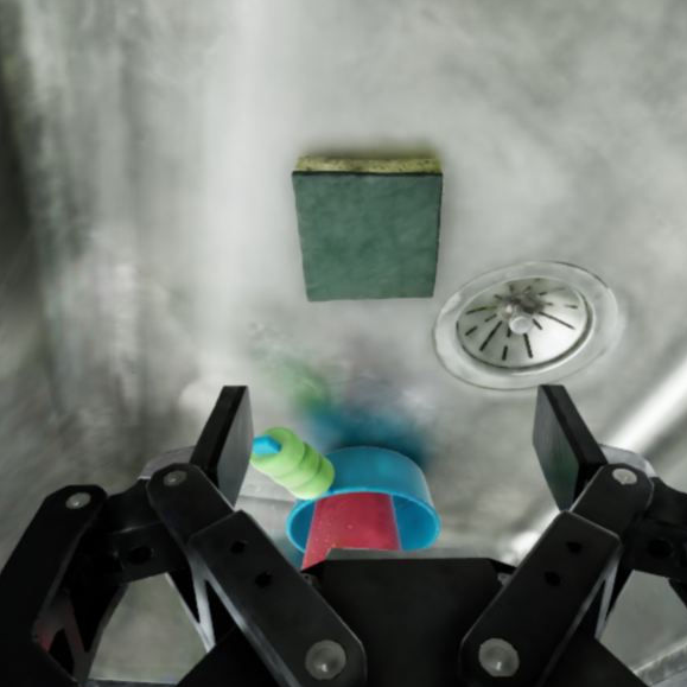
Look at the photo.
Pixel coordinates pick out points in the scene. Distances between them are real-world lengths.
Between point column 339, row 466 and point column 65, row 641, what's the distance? Approximately 32.0 cm.
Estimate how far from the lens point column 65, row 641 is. That's 11.0 cm.
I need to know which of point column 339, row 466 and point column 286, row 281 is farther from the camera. That's point column 339, row 466.
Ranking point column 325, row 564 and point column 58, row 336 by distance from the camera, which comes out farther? I think point column 58, row 336.
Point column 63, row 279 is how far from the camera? Maybe 30.4 cm.
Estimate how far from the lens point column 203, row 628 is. 12.1 cm.
